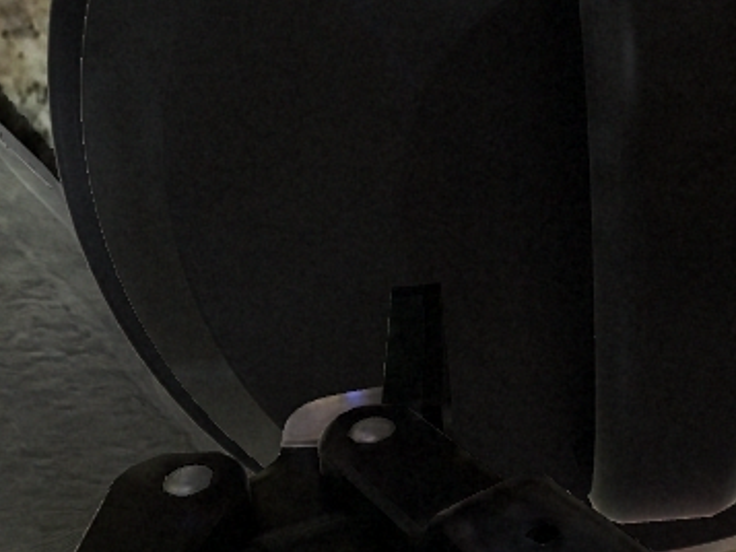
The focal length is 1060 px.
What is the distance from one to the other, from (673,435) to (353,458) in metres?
0.093

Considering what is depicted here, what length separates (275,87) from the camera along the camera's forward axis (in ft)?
0.709

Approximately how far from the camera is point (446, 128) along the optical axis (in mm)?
211

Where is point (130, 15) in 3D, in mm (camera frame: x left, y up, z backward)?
(50, 56, -229)

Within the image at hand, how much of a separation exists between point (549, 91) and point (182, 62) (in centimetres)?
7.5

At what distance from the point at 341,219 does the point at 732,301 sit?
0.086m

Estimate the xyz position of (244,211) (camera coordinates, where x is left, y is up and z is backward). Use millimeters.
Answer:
(26, 14, -229)

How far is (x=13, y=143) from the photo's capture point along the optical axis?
29.3 cm

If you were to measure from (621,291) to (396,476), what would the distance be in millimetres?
78

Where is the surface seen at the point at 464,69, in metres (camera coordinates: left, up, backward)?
(-0.019, 0.041, -0.206)

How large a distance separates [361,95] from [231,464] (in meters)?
0.115

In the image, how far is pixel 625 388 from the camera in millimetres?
179

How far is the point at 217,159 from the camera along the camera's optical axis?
0.226 m

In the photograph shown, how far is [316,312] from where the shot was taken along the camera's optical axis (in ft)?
0.773

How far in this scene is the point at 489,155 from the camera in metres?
0.212

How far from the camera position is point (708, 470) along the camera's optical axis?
18.9 centimetres

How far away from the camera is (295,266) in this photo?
0.232 meters
